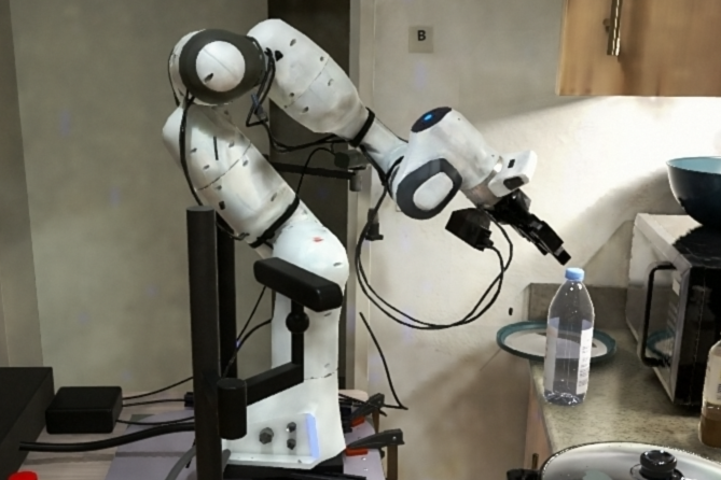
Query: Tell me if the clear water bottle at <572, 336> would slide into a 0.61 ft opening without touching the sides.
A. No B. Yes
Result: B.
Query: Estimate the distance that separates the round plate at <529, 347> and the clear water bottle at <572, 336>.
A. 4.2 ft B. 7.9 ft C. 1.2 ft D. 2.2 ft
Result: C.
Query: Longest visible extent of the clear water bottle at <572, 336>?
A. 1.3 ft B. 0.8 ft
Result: B.
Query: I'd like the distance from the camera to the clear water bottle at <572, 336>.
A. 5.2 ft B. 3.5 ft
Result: A.
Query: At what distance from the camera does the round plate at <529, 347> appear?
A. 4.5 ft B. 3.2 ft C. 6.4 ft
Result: C.
